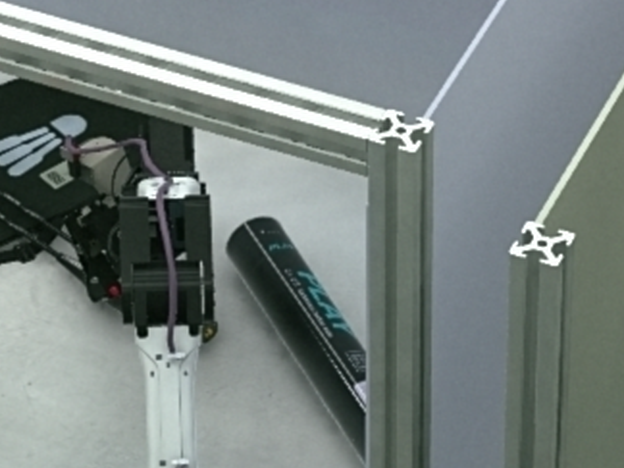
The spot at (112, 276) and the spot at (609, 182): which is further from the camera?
the spot at (112, 276)
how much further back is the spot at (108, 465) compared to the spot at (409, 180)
1.14 m
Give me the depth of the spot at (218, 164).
4.79 m
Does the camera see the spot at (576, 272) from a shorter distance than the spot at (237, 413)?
yes
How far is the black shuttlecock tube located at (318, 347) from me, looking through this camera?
4.47 m
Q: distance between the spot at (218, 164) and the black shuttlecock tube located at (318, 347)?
0.39 m
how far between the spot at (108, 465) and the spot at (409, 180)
1.21 m
